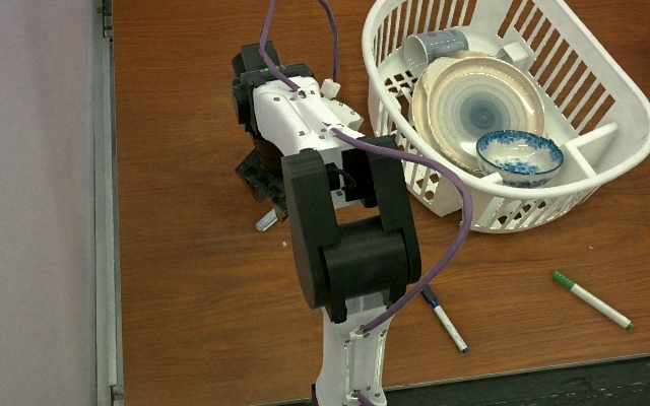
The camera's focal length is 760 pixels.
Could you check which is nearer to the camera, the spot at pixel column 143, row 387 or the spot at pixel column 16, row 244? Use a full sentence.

The spot at pixel column 143, row 387 and the spot at pixel column 16, row 244 differ in depth, and the closer of them is the spot at pixel column 16, row 244.

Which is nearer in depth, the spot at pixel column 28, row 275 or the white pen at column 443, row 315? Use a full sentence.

In this photo, of the spot at pixel column 28, row 275 and the white pen at column 443, row 315, the one closer to the camera is the spot at pixel column 28, row 275.

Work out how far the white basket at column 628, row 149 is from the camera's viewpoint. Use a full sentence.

Looking through the camera, the white basket at column 628, row 149 is about 1038 mm away.

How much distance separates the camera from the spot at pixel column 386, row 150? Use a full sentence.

Along the camera's viewing axis, the spot at pixel column 386, row 150 is 568 mm out.

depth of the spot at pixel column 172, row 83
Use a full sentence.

The range from the camera to the spot at pixel column 172, row 83 is 1172 mm.

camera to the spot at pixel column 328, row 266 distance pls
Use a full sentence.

By my estimate, the spot at pixel column 328, row 266 is 587 mm from the camera.

